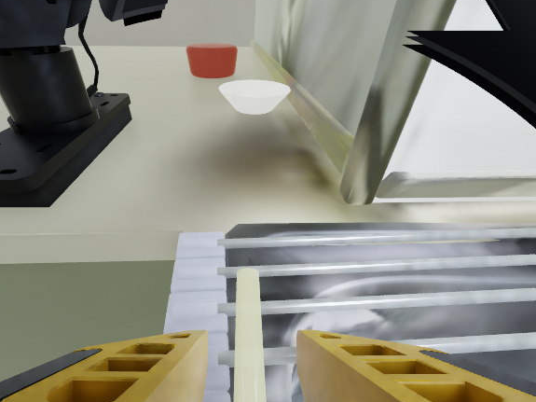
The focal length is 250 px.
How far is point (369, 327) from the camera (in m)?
0.15
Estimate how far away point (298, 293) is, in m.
0.13
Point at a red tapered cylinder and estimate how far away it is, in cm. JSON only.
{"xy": [199, 56], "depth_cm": 48.8}
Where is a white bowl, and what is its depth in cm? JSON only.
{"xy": [246, 92], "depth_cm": 38.0}
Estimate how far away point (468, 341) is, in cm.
10.1
